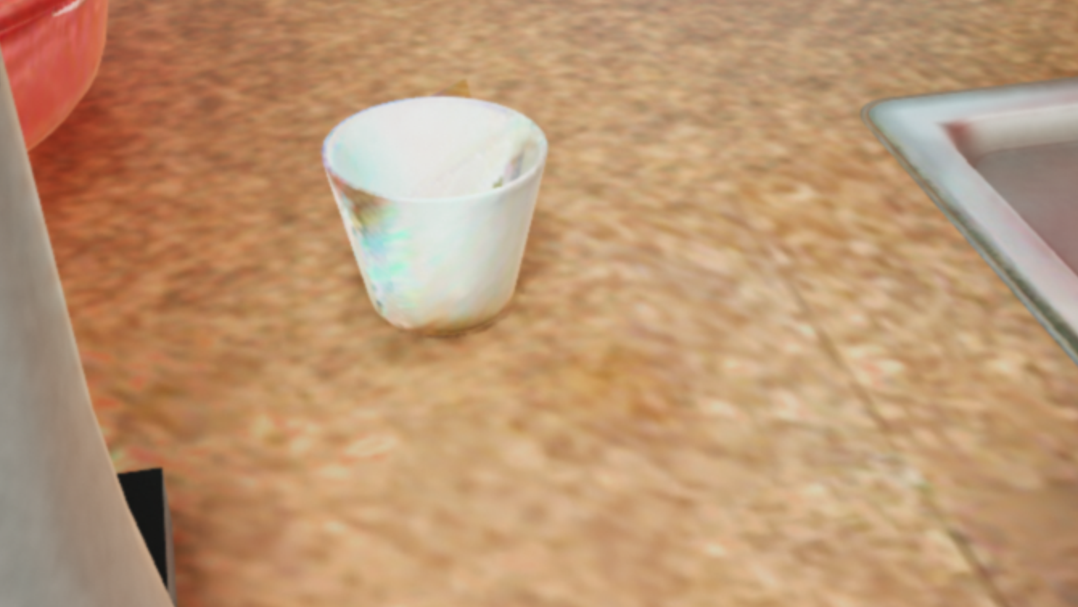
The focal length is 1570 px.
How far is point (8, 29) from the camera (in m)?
0.450
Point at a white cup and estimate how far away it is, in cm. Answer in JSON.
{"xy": [438, 245], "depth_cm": 39.5}
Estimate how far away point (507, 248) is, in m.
0.408
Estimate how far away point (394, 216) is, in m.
0.389
